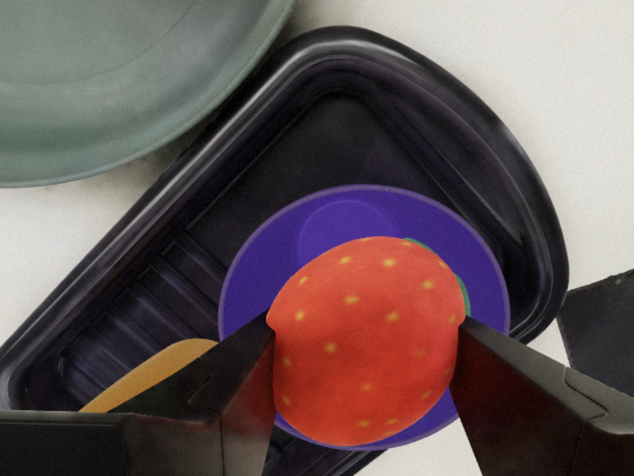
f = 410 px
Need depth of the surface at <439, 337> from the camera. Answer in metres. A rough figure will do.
0.09 m
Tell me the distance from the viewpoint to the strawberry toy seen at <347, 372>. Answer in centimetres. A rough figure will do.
8 cm
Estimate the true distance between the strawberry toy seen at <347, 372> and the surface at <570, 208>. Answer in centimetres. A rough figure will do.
16 cm
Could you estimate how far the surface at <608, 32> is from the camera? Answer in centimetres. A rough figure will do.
17 cm
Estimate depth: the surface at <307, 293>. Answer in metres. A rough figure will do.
0.09 m
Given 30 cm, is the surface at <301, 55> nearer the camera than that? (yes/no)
yes
